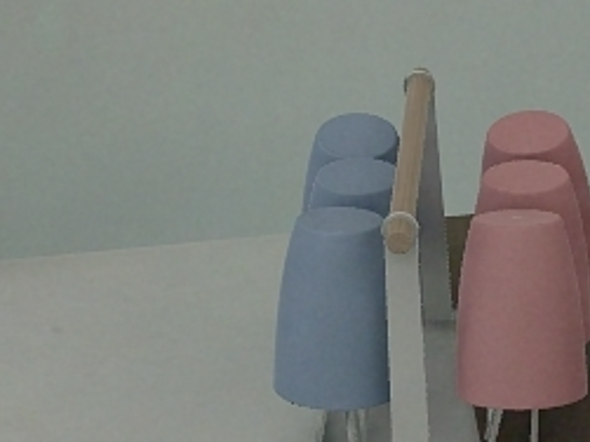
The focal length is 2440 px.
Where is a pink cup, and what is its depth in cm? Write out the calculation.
Location: (532, 297)
Opposite edges: (521, 209), (521, 409)
Apparent size = 409 - 209 = 200 px
Real size ≈ 11.8 cm
Distance = focal length * real size / apparent size = 2440 * 11.8 / 200 = 144.0 cm
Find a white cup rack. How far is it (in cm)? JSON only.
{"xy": [412, 238], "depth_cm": 139.0}
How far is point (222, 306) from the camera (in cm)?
170.5
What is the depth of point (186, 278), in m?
1.751
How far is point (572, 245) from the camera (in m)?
1.480
